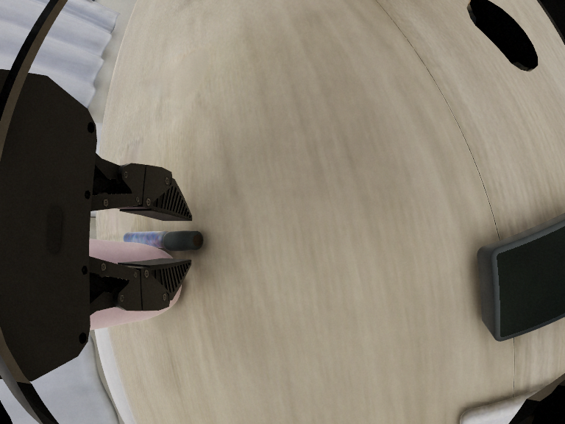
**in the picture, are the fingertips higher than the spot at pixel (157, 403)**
yes

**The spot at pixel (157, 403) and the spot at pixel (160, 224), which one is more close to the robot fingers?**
the spot at pixel (160, 224)

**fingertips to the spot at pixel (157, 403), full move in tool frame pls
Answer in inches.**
left 3.1 inches, down 8.6 inches, forward 2.8 inches

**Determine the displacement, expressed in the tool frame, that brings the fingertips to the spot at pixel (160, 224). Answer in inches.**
left 1.7 inches, up 0.6 inches, forward 2.0 inches

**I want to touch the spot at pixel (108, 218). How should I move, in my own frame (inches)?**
left 7.4 inches, up 1.1 inches, forward 5.2 inches

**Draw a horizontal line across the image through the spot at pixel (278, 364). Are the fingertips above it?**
yes

